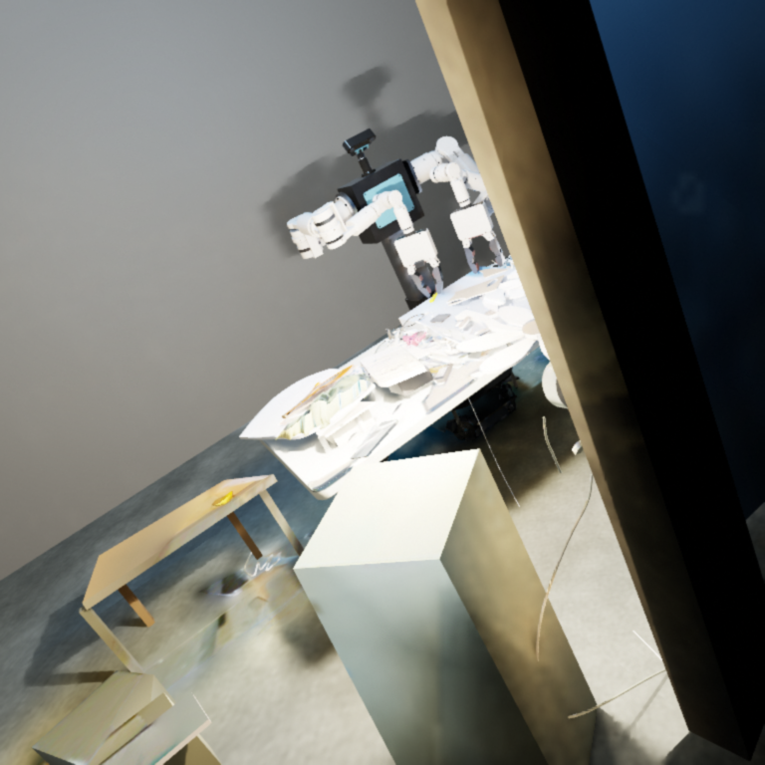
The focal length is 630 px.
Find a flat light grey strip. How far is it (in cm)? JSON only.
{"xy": [370, 444], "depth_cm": 198.0}
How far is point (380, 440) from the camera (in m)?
1.979
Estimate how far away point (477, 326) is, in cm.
234.7
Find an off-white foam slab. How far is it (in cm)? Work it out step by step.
Location: (390, 362)
Opposite edges: (369, 374), (415, 356)
Size in pixels = √((415 - 369)² + (374 - 356)²) = 49 px
Real size ≈ 17.4 cm
Depth = focal length × real size / size in pixels = 630 × 17.4 / 49 = 223.7 cm
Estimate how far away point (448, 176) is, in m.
2.628
